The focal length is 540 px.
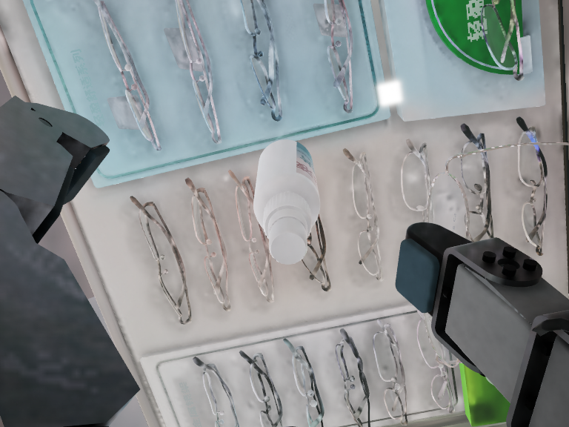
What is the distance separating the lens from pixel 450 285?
0.18m

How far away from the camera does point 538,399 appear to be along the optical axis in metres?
0.14

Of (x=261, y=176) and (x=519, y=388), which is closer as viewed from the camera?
(x=519, y=388)

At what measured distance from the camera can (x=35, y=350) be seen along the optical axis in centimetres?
7.3

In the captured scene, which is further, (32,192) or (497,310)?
(497,310)

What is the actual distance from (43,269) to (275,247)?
12.5 centimetres

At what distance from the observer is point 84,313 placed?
8.8 cm

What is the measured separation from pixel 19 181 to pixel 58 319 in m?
0.04

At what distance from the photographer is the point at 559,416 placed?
0.13 metres

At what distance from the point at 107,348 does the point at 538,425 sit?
11.6 centimetres

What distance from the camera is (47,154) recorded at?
0.13m

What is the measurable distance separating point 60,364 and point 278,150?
219mm

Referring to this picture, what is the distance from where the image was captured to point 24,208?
107 millimetres

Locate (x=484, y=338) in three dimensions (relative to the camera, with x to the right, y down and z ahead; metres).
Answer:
(0.059, 0.037, 0.160)

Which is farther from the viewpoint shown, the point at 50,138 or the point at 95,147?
the point at 95,147

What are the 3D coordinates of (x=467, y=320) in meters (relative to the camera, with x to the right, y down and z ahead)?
(0.056, 0.033, 0.168)

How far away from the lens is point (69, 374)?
0.243 ft
